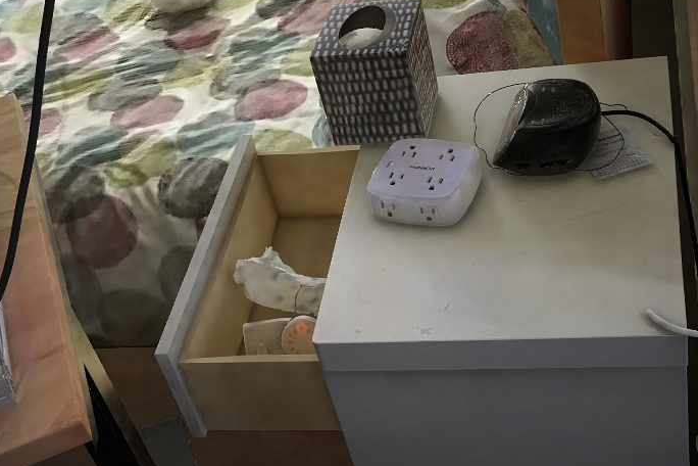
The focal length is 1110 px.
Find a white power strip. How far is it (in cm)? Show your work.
Location: (410, 165)
Endpoints: (372, 175), (477, 187)
Apparent size = √((477 - 372)² + (187 - 175)²) = 106 px
True size ≈ 11.5 cm
Depth = focal length × true size / apparent size = 1110 × 11.5 / 106 = 120.4 cm
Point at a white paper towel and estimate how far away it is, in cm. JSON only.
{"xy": [282, 293], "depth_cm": 135.4}
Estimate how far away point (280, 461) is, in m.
1.877
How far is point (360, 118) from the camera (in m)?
1.304
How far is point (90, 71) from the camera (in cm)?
221.3
